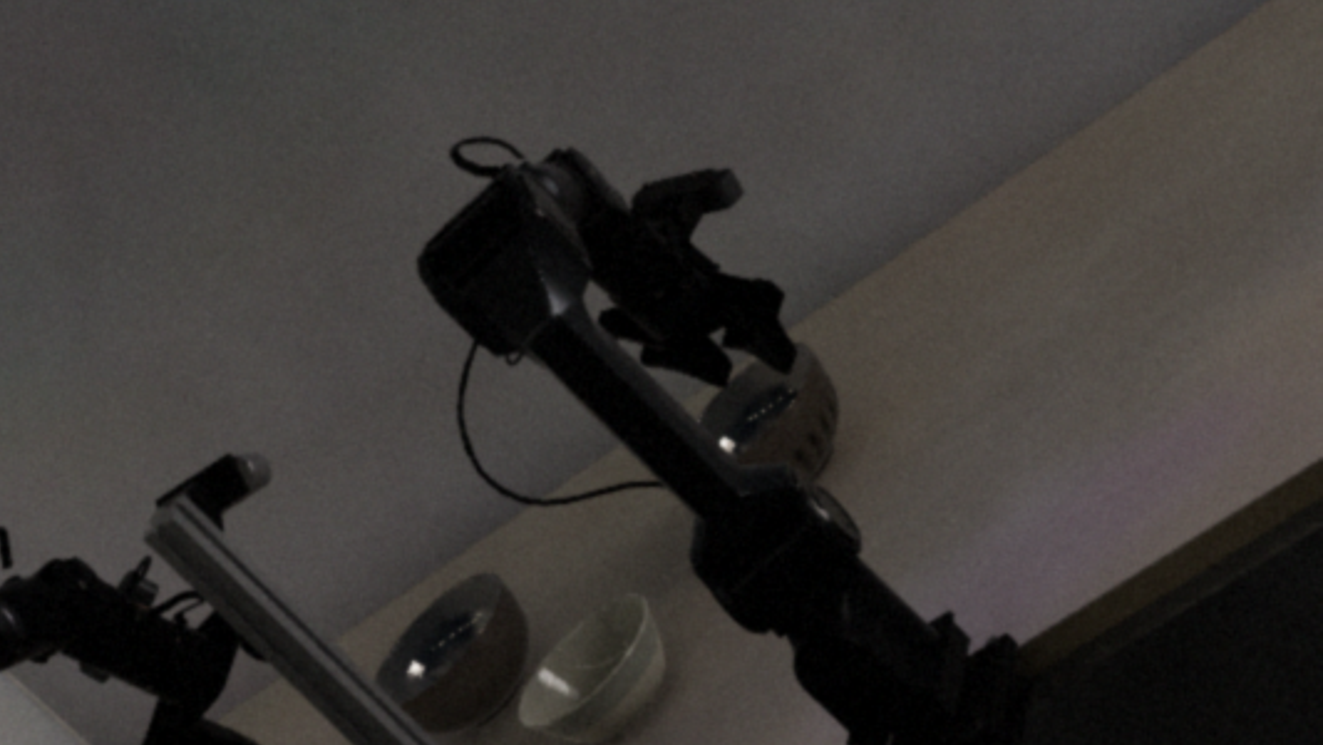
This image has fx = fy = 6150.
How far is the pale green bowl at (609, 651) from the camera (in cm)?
462.3
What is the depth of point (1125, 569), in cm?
416.8
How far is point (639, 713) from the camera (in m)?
4.611
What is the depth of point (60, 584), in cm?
451.0
